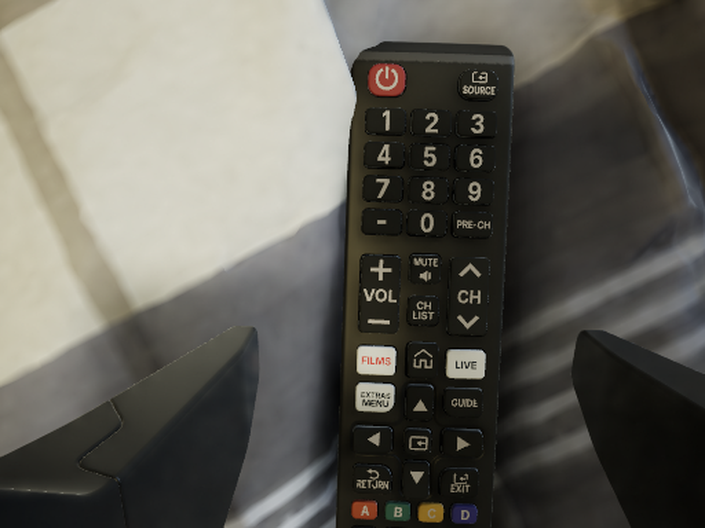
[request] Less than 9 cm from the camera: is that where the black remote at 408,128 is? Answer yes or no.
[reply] No
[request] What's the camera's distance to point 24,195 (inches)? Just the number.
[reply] 5.7
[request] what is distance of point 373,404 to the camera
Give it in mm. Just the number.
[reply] 158
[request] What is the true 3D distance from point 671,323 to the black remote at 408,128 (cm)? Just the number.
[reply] 8.4
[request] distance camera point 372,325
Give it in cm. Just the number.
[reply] 15.6
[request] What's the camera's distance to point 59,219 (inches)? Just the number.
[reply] 5.6
